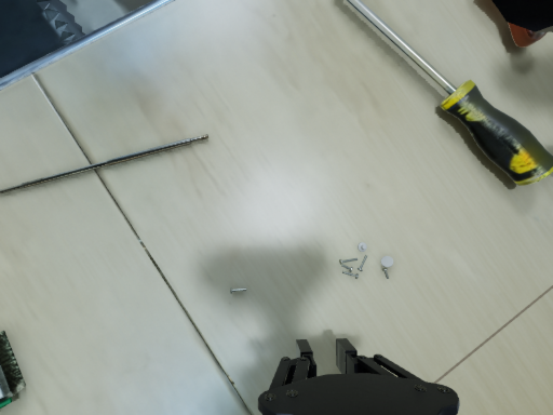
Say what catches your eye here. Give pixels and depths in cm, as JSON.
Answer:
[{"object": "thin metal rod", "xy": [24, 185], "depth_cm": 20.4}]

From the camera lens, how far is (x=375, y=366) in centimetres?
14.7

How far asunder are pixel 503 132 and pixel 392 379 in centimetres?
21.3

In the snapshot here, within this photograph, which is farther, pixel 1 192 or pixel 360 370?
pixel 1 192

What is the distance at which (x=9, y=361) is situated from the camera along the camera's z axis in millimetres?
191

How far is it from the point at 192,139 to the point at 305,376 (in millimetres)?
186

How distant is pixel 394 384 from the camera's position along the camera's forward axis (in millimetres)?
125

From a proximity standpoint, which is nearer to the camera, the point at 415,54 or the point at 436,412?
the point at 436,412

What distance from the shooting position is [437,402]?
0.112m

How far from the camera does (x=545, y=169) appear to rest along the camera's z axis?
0.696ft

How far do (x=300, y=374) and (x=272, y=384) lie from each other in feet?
0.057

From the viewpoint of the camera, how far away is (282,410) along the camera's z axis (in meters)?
0.106

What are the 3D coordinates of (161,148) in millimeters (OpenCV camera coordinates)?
(-94, -48, 214)

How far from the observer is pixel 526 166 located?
0.216 m

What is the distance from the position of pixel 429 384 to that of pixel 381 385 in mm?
23

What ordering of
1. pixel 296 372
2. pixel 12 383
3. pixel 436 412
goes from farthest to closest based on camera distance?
pixel 12 383, pixel 296 372, pixel 436 412

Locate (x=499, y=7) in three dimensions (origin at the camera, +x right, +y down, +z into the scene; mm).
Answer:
(10, -9, 12)

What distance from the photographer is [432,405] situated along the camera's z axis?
110mm
